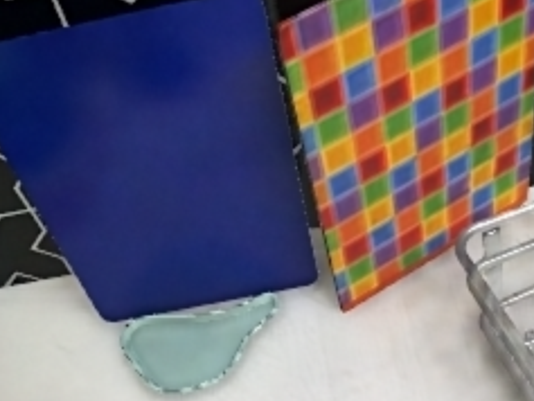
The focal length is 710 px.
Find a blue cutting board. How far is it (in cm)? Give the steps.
Pixel: (165, 158)
Edges: (22, 189), (290, 133)
Size in the image = sqrt((290 - 22)^2 + (189 - 133)^2) = 274 px
Real size: about 22.4 cm
Distance from the camera = focal length * real size / size in the image = 710 * 22.4 / 274 = 58.0 cm
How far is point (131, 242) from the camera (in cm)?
63.6
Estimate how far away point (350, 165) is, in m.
0.563
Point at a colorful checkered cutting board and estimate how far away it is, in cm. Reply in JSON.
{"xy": [393, 107], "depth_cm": 54.9}
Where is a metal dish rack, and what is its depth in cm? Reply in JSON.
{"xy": [490, 296], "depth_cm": 52.2}
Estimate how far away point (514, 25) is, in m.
0.569
